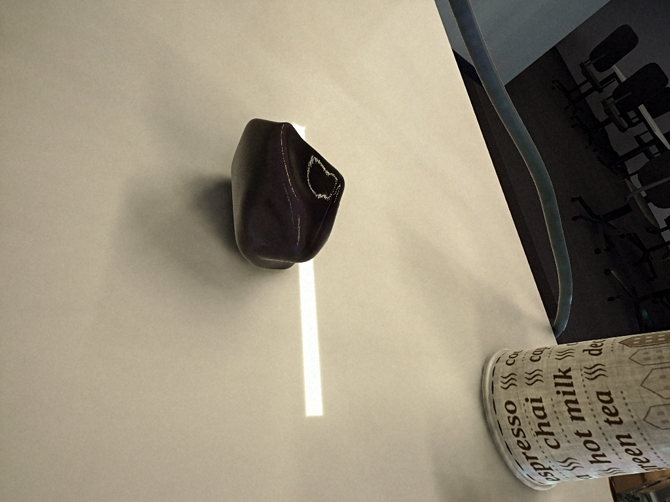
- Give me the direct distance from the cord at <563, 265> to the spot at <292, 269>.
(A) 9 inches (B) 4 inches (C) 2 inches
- (A) 9 inches
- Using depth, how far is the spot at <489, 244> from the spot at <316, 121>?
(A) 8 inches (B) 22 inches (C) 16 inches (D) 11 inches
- (A) 8 inches
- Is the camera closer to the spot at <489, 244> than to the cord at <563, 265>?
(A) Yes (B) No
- (B) No
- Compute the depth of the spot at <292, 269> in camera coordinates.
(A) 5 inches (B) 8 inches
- (B) 8 inches
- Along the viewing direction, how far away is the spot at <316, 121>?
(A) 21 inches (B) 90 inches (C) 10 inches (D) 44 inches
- (C) 10 inches
